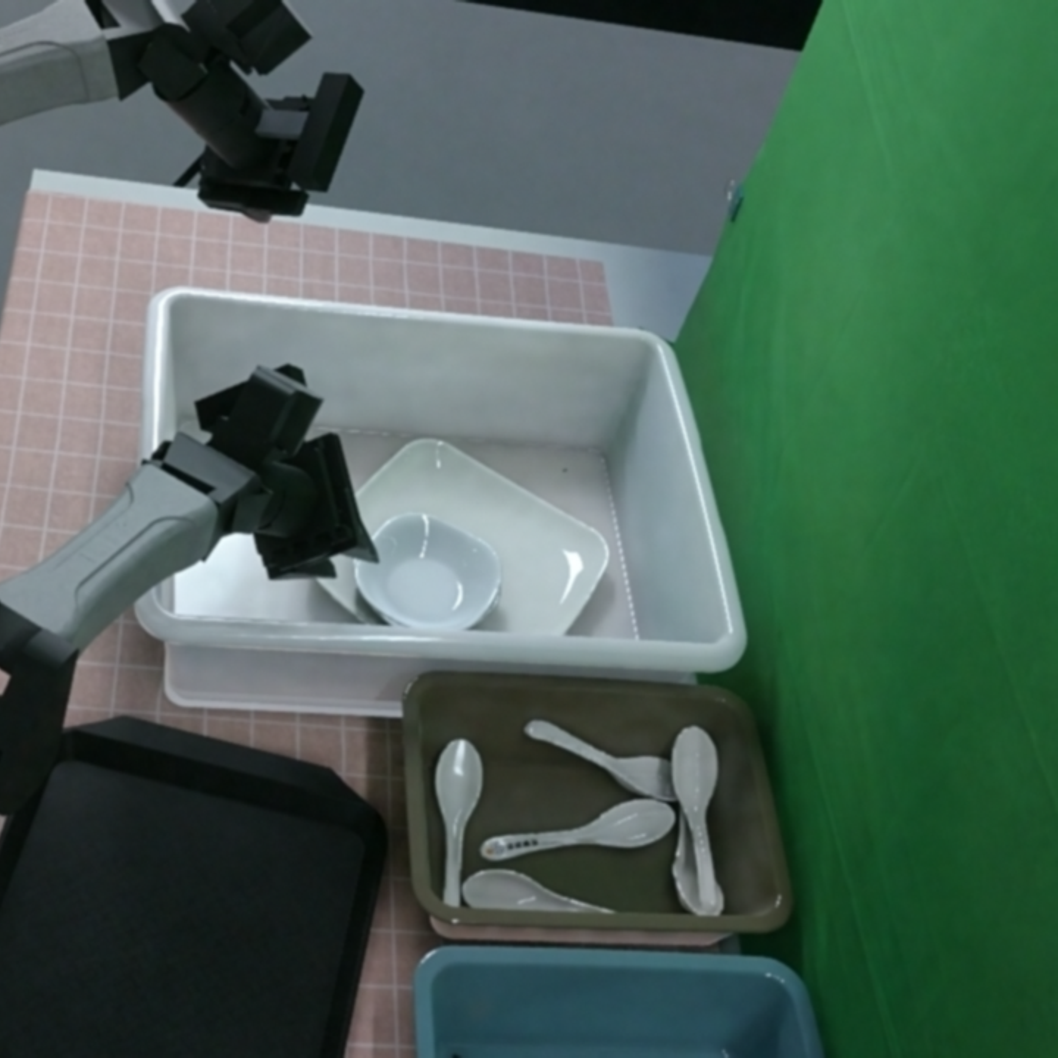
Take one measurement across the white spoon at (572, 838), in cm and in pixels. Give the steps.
Actual span ≈ 16.4 cm
Edge pixels: (489, 859), (674, 813)
Span in the image = √((674 - 489)² + (859 - 813)²) = 191 px
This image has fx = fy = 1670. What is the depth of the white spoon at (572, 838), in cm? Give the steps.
Depth = focal length · actual span / span in the image = 1670 · 16.4 / 191 = 143.4 cm
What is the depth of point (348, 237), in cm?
187.9
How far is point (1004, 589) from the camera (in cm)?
105.5
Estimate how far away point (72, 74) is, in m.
1.208
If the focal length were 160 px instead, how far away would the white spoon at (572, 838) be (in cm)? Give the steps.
Depth = focal length · actual span / span in the image = 160 · 16.4 / 191 = 13.7 cm
